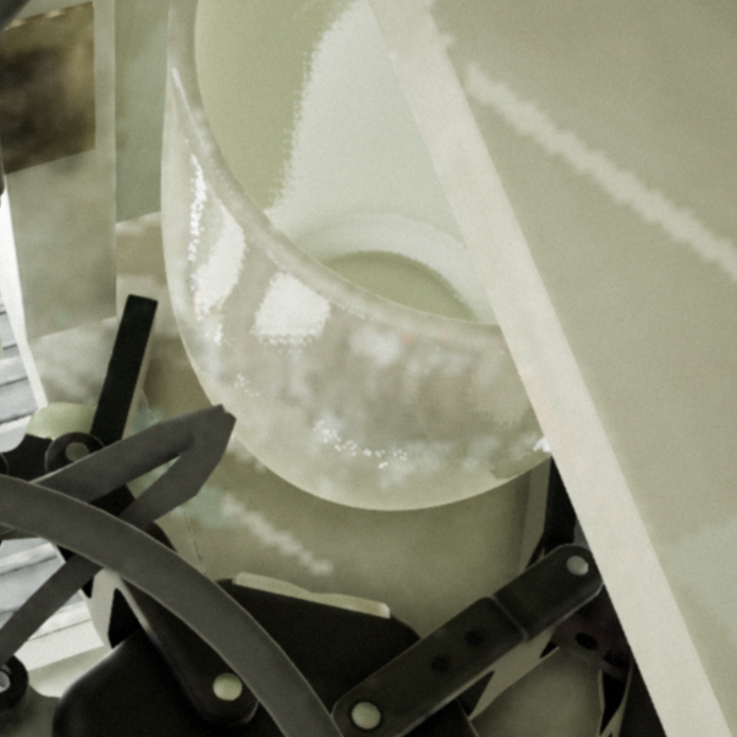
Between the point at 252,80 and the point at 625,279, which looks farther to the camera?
the point at 252,80

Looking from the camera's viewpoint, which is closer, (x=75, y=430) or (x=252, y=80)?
(x=252, y=80)

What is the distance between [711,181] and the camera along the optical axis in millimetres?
202

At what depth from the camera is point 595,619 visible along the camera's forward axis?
1.227ft

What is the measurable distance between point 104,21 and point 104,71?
0.053ft

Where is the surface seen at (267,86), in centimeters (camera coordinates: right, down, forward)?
(-1.9, -5.4, 36.0)

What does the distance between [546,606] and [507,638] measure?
0.045 ft

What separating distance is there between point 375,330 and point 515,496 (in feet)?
0.50

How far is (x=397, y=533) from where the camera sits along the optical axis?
0.41 metres

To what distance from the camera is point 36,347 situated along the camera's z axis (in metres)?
0.41

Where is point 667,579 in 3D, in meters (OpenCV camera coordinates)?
(0.030, 0.021, 0.187)

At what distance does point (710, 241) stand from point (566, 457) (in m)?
0.03

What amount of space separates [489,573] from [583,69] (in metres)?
0.22

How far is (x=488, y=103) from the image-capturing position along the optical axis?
20.2cm

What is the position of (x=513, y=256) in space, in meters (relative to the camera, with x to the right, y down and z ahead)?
(0.015, -0.012, 0.201)

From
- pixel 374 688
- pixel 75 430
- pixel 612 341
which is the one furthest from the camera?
pixel 75 430

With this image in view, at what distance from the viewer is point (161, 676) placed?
347 mm

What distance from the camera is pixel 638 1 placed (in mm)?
208

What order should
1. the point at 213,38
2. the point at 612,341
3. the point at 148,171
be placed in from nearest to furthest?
1. the point at 612,341
2. the point at 213,38
3. the point at 148,171

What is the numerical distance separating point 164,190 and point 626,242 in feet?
0.42

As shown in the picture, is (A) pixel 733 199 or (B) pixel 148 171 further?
(B) pixel 148 171

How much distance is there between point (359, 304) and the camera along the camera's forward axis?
0.26m

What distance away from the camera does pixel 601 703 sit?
1.262 feet
